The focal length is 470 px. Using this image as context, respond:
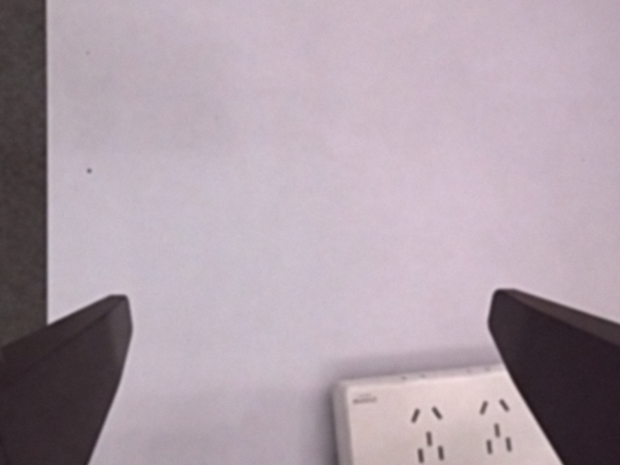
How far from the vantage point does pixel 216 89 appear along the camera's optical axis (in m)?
0.312

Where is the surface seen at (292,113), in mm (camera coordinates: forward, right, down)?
(322, -13, -79)

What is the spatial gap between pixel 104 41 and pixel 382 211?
0.695 feet

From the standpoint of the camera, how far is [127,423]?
0.263m

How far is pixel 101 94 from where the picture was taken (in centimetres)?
29.2

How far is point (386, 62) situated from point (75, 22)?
0.209 meters

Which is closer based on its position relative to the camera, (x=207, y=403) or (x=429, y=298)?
(x=207, y=403)

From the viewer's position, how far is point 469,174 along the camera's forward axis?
1.139 feet

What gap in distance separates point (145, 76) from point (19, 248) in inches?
26.85

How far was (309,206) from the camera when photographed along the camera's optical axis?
314 millimetres

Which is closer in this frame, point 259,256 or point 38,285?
point 259,256

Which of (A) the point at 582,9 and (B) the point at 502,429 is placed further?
(A) the point at 582,9

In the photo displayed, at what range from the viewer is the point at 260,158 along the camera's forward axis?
1.022ft

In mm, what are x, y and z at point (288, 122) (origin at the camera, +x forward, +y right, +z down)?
(321, -16, -73)

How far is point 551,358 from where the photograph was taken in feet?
0.313

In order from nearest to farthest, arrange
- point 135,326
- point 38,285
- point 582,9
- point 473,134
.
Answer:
point 135,326 → point 473,134 → point 582,9 → point 38,285

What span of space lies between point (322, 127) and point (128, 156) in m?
0.129

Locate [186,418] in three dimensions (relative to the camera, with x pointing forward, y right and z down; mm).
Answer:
(272, -75, 112)

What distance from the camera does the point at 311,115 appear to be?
32.6 cm

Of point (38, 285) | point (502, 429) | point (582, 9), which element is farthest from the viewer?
point (38, 285)

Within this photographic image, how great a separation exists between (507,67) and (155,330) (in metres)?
0.308

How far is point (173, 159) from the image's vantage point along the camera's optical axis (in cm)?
29.7

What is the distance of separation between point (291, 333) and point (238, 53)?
18.8 centimetres
